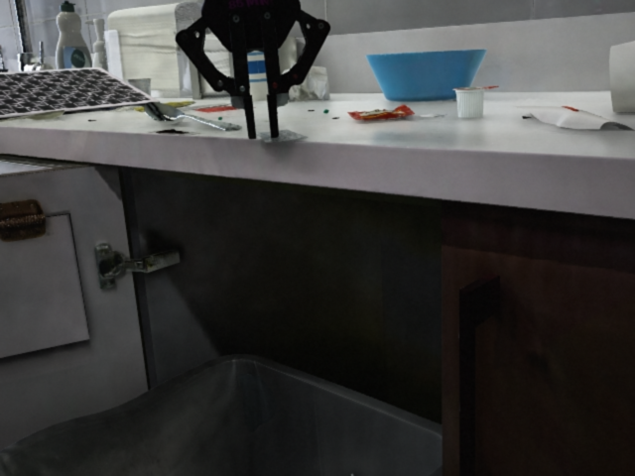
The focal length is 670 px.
1. farther from camera: the grey packet at (285,133) than the dish soap bottle at (70,55)?
No.
2. Need to know how much deeper the blue bowl at (414,82) is than the small red packet at (403,111). Roughly is fine. Tell me briefly.
8 inches.
3. At what distance from the camera does the metal spoon at (176,115) appear? Roughly is fine. Tell me briefly.
Maybe 32 inches.
4. what depth is the surface at (321,345) at
Roughly is fine. Tell me briefly.
Depth: 46 inches.
